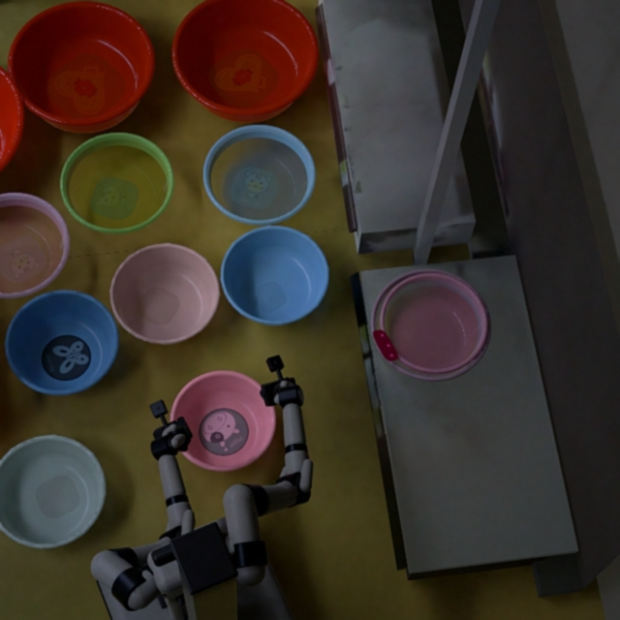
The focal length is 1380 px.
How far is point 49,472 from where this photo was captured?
425.5 cm

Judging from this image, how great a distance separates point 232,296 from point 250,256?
0.576 feet

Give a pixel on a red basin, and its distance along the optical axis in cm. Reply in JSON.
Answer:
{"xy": [251, 67], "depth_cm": 487.1}

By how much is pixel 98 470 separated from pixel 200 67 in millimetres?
1540

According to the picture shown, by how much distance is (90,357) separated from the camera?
4410mm

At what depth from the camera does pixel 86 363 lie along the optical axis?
173.28 inches

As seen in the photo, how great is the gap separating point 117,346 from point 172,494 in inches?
26.28

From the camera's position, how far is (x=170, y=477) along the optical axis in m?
3.823

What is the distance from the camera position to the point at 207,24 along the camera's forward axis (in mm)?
4846

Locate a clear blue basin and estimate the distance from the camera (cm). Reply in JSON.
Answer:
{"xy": [271, 177], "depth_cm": 469.8}

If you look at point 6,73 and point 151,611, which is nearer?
point 151,611

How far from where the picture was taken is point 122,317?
4.398 m

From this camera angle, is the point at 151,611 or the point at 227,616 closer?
the point at 227,616

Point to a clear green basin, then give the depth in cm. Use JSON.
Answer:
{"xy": [104, 185], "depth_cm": 465.9}

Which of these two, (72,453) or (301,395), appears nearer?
(301,395)

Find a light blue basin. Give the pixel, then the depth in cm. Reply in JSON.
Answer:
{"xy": [259, 276], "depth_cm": 454.9}

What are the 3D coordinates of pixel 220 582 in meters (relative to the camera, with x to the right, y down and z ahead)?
(-0.189, 0.576, 2.910)

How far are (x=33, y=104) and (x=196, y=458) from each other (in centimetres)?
134.0

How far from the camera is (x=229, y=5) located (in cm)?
482.4

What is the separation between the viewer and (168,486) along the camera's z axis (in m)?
3.815

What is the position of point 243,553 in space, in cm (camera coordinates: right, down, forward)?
(-16.8, 61.8, 349.5)

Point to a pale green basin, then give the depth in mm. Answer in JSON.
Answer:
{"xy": [60, 498], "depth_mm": 4223}
